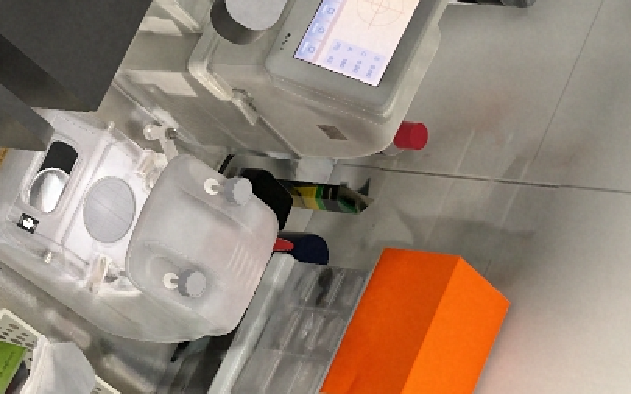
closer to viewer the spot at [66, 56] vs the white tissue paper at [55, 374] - The spot at [66, 56].
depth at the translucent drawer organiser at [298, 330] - 2.69 m.
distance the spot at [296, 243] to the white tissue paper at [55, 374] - 0.41 m.
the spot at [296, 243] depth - 2.83 m.
